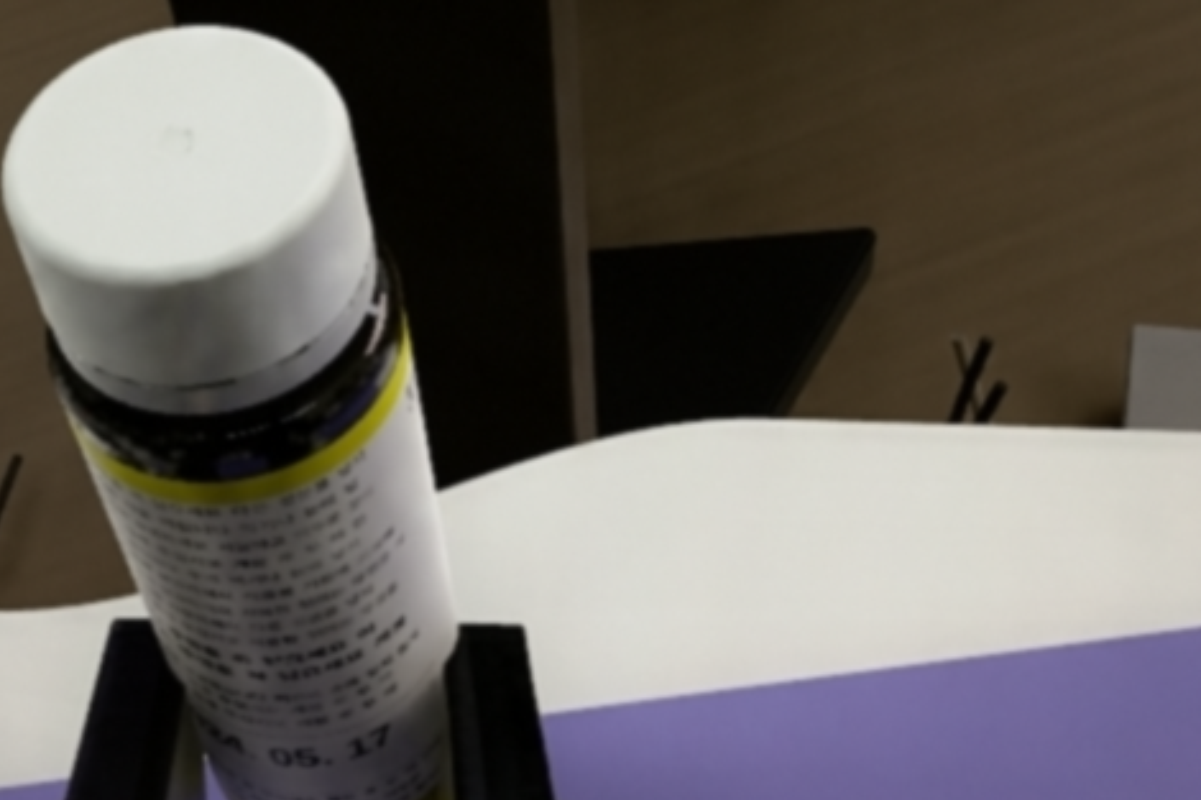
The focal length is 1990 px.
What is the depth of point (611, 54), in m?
1.30
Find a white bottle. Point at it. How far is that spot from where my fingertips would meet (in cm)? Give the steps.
Where the fingertips would meet: pixel (322, 723), depth ≈ 17.1 cm
White bottle: pixel (292, 668), depth ≈ 14.5 cm
Ahead = object depth - fingertip depth = 14.5 - 17.1 = -2.6 cm
Right of the fingertips ≈ -0.2 cm
Down from the fingertips ≈ -0.9 cm
Total distance = sqrt(ahead^2 + right^2 + down^2) = sqrt((-2.6)^2 + (-0.2)^2 + (-0.9)^2) = 2.8 cm
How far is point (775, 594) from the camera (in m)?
0.21
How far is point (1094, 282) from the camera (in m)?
1.15
